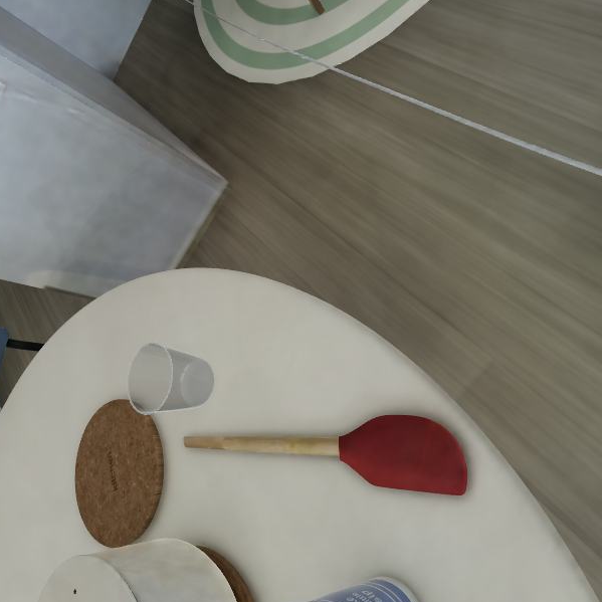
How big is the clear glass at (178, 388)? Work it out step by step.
Actual size ≈ 9.3 cm
Endpoints: (128, 371), (208, 398)
Size in pixels = √((208 - 128)² + (398 - 371)²) = 84 px
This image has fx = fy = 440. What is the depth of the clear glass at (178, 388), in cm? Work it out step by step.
Distance = focal length · actual size / size in pixels = 440 · 9.3 / 84 = 48.7 cm
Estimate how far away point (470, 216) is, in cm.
114.8
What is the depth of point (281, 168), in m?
1.55
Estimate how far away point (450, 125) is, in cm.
121.1
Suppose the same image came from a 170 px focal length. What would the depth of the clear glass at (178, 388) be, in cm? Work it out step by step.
Distance = focal length · actual size / size in pixels = 170 · 9.3 / 84 = 18.8 cm
